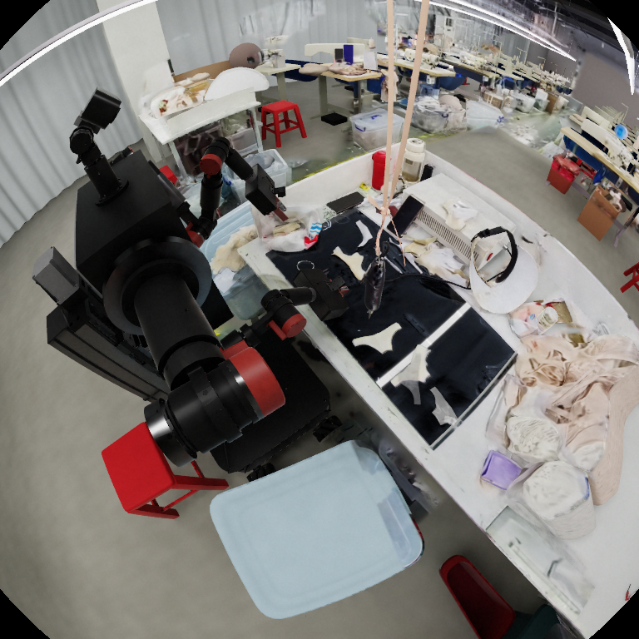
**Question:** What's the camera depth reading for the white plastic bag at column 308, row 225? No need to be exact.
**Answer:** 95 cm

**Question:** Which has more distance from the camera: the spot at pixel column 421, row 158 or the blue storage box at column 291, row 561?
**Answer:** The spot at pixel column 421, row 158

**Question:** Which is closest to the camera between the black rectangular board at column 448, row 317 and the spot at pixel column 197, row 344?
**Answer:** The spot at pixel column 197, row 344

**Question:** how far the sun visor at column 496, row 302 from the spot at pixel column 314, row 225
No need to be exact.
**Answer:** 67 cm

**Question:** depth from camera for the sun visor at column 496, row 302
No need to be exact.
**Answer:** 84 cm

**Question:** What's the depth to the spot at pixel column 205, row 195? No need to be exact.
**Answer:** 69 cm

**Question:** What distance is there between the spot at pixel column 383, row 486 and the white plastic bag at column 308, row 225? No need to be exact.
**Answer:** 87 cm

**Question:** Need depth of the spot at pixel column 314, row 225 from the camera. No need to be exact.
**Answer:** 95 cm

